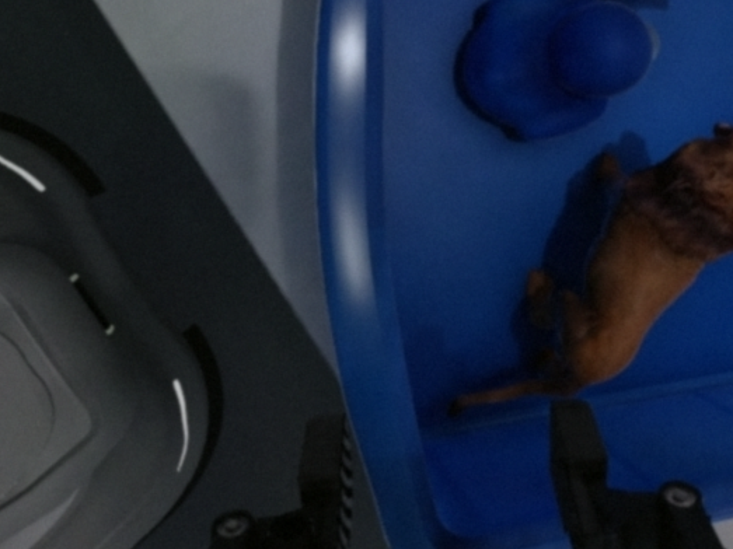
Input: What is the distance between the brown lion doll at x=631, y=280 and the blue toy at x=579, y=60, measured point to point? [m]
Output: Just about 0.062 m.
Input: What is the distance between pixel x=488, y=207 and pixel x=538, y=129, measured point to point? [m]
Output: Just about 0.032 m.
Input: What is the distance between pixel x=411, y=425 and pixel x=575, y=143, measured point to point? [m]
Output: Just about 0.120 m.
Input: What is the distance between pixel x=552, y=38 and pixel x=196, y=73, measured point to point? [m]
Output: Just about 0.103 m.
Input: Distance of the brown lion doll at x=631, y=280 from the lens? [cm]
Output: The camera is 22.4 cm from the brown lion doll at x=631, y=280.
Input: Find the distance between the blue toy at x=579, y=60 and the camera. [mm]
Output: The camera is 221 mm from the blue toy at x=579, y=60.
